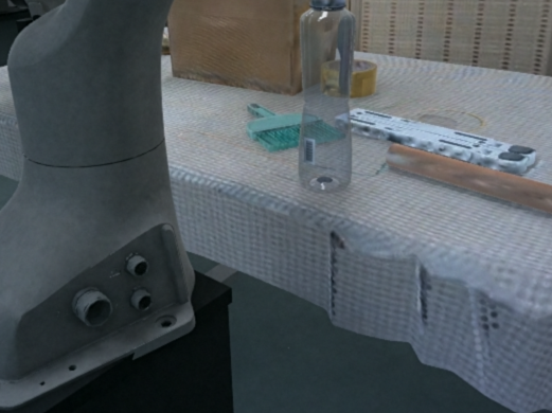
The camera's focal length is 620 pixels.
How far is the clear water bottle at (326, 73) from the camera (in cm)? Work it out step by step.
Physical span ≈ 21.3 cm
Endpoints: (325, 193), (328, 7)
Apparent span = sqrt((328 - 325)^2 + (193 - 7)^2) = 186 px
Distance = focal length * physical span / apparent span = 620 * 21.3 / 186 = 71.0 cm
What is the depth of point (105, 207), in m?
0.45
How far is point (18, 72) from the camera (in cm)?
43.0
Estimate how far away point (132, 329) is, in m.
0.48
